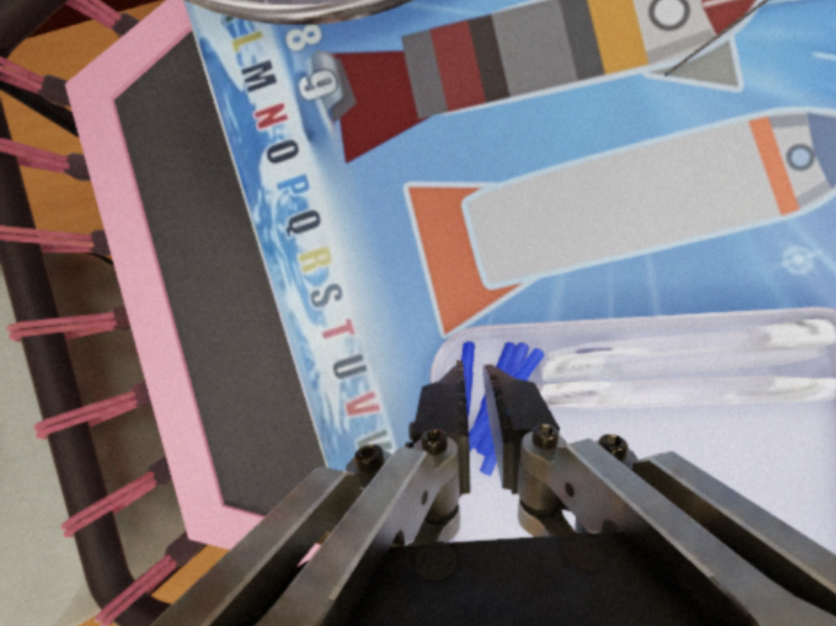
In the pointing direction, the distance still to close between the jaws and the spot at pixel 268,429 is eight inches.
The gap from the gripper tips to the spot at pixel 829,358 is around seven inches.
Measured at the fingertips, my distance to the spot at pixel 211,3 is nine inches.
